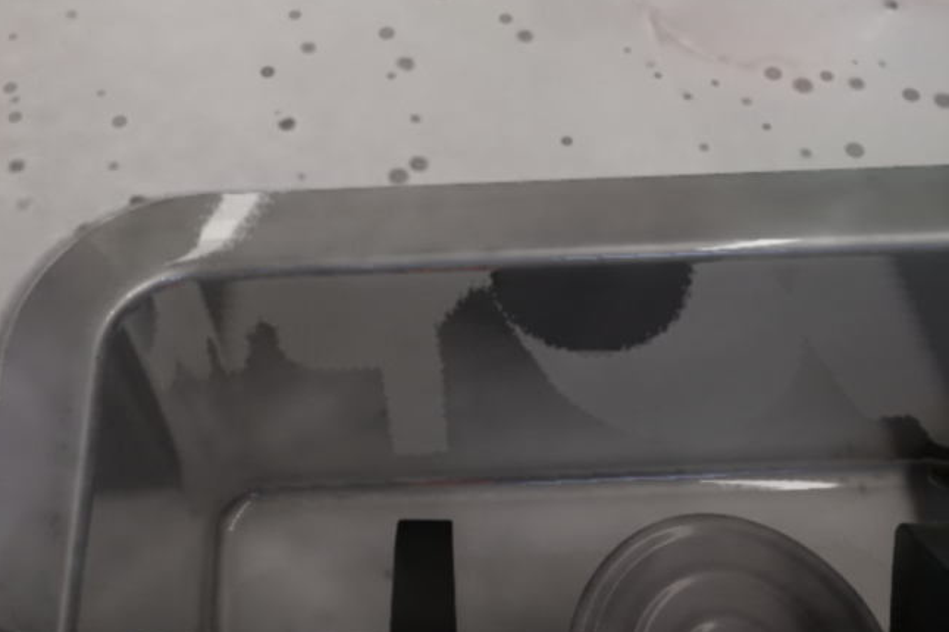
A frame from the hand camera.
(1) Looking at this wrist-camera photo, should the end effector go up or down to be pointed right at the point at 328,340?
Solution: up
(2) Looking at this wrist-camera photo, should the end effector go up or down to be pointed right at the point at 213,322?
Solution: up
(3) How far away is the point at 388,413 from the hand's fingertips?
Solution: 0.072 m
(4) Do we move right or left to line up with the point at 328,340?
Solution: left
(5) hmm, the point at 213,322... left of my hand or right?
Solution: left
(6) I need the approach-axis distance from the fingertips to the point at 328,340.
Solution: 0.046 m
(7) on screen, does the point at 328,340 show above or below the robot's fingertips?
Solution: above
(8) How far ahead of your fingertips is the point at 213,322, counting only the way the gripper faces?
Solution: 0.041 m
